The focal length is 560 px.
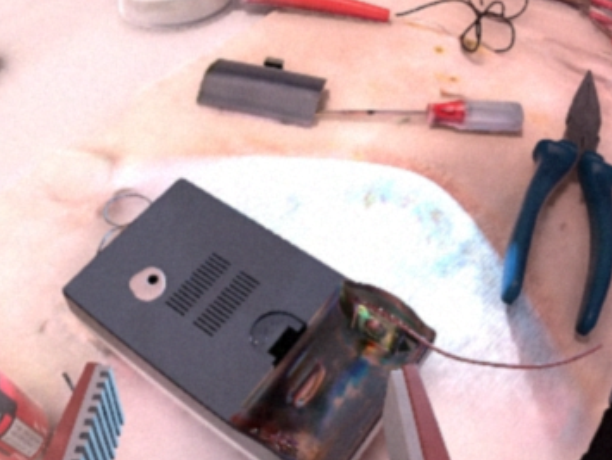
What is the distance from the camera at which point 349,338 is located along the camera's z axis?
0.226m

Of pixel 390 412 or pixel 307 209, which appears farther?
pixel 307 209

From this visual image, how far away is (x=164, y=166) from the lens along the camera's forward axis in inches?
11.34

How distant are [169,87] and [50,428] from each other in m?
0.210

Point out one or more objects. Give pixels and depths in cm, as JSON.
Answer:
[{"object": "blue handled pliers", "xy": [557, 166], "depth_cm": 27.3}, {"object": "dark grey curved shell", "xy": [256, 99], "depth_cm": 30.9}, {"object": "dark grey rectangular box", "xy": [250, 321], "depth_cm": 19.9}]

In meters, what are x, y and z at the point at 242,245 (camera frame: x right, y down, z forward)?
(-0.025, 0.006, 0.218)

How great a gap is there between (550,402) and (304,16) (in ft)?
0.966

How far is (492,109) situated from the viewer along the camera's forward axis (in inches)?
11.82

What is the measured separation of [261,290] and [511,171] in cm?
16.6

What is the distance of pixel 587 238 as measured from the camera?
0.269 meters

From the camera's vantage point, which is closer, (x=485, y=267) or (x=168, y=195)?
(x=168, y=195)

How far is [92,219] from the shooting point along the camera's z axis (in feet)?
0.873

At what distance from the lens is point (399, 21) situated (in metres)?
0.377

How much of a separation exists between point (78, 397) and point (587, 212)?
0.265 metres

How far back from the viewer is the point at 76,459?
0.103 meters

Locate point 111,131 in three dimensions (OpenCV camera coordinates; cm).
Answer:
(-11.0, -5.7, 30.3)

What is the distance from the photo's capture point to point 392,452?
126mm

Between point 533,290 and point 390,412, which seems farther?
point 533,290
